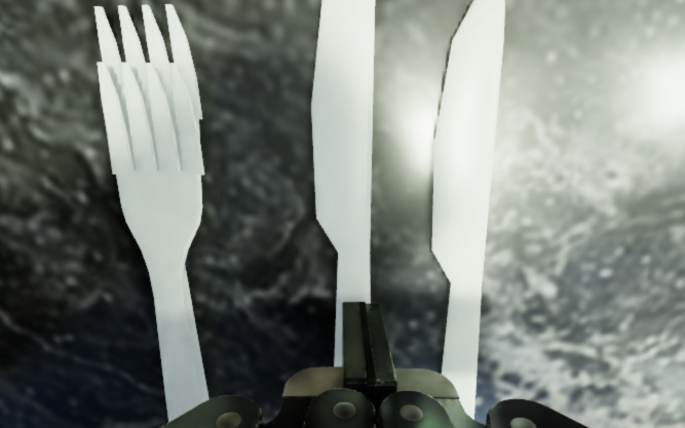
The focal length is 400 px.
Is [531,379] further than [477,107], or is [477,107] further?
[531,379]

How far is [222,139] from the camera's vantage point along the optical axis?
0.107m

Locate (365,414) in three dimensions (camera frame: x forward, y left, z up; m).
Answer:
(0.069, -0.004, -0.035)

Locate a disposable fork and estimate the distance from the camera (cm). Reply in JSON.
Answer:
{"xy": [161, 242], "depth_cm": 10.3}

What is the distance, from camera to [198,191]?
0.339ft

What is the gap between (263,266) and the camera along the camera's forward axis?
0.377 ft

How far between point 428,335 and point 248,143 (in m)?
0.077

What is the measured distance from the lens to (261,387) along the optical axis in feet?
0.404

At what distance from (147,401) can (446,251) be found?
103mm

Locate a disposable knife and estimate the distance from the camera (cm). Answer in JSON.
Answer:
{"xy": [345, 55], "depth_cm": 10.1}

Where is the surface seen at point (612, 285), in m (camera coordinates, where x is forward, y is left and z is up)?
(0.118, -0.079, -0.021)

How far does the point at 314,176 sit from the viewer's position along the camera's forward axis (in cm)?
10.8

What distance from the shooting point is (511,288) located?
118 mm

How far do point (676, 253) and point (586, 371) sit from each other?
43mm

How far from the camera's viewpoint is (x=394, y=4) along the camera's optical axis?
101mm

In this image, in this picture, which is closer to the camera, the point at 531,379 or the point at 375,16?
the point at 375,16

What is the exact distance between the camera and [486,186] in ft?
0.358
